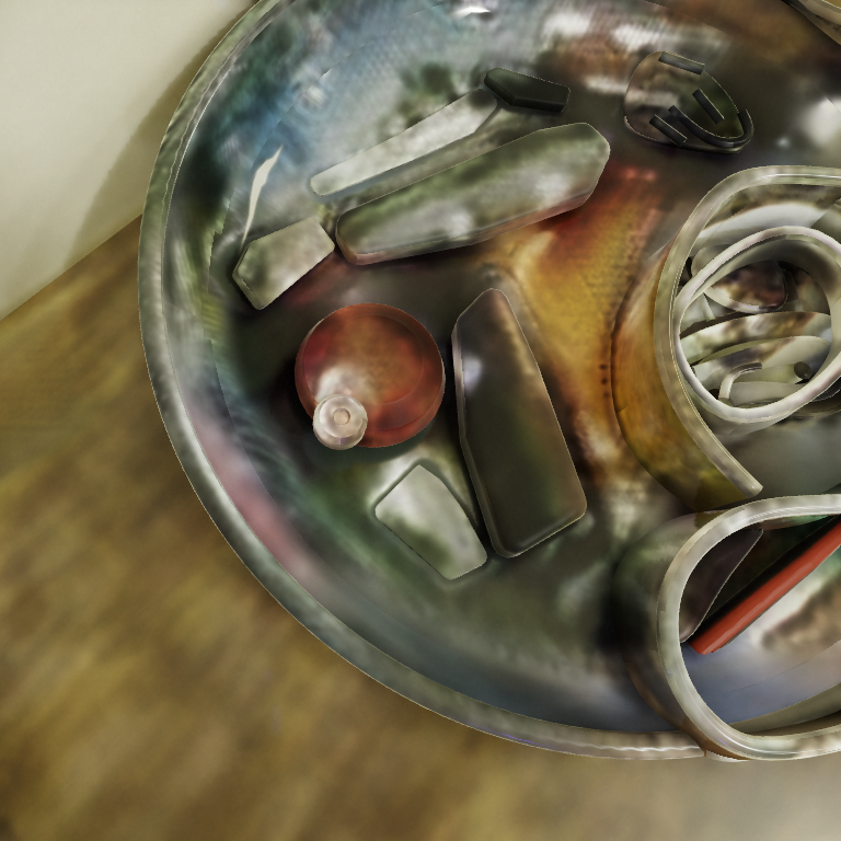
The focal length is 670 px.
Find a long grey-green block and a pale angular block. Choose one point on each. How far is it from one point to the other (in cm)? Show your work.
Long grey-green block: pixel (487, 192), depth ≈ 23.4 cm
Pale angular block: pixel (289, 261), depth ≈ 21.7 cm
Gap across the image ≈ 7.1 cm
Depth gap = 23.4 - 21.7 = 1.7 cm
Distance = √(gap across the image² + depth gap²) = √(7.1² + 1.7²) = 7.3 cm
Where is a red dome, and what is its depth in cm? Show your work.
Location: (349, 384)
Edge pixels: (300, 398), (439, 352)
Span in the image = √((439 - 300)² + (398 - 352)²) = 146 px
Physical span ≈ 4.4 cm
Distance = focal length · physical span / span in the image = 670 · 4.4 / 146 = 20.2 cm
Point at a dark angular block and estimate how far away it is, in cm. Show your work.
Location: (519, 429)
Edge pixels: (463, 312), (545, 539)
Span in the image = √((545 - 463)² + (539 - 312)²) = 241 px
Physical span ≈ 7.7 cm
Distance = focal length · physical span / span in the image = 670 · 7.7 / 241 = 21.4 cm
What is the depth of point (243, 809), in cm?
19.6
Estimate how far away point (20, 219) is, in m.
0.212
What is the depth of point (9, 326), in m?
0.231
